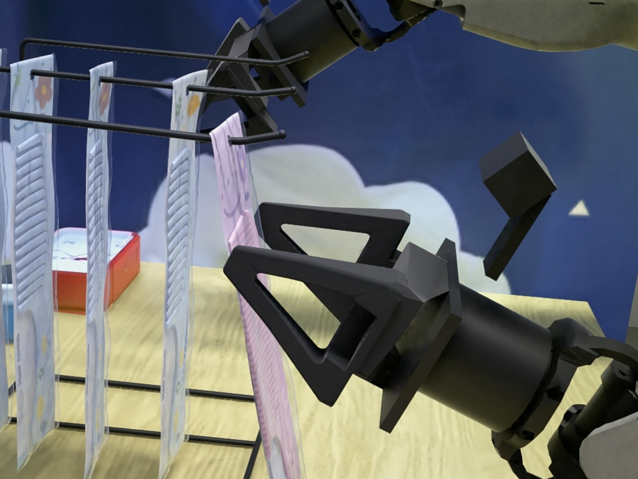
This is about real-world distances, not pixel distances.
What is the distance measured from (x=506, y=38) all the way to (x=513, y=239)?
0.316 meters

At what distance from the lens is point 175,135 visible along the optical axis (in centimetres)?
42.9

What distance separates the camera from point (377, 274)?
395 mm

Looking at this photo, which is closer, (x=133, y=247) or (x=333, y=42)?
(x=333, y=42)

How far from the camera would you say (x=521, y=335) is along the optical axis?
429mm

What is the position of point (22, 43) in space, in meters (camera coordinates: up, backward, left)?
(0.140, -0.648, 0.212)

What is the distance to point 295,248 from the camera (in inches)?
18.68

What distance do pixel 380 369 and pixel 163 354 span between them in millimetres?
174

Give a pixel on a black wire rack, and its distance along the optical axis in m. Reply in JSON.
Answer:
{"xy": [152, 131], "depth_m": 0.430}

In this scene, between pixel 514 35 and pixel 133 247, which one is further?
pixel 133 247

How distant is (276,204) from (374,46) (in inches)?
11.69

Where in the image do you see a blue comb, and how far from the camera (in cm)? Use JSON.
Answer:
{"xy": [179, 290], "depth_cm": 56.9}

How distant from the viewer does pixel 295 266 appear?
1.324ft

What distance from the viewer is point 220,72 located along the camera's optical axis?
685 mm

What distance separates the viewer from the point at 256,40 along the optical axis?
689mm

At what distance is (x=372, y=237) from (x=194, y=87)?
0.489 feet

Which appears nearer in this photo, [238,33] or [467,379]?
[467,379]

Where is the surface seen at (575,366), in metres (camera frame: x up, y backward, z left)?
(-0.059, -0.425, -0.120)

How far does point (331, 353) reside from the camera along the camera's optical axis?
1.335 ft
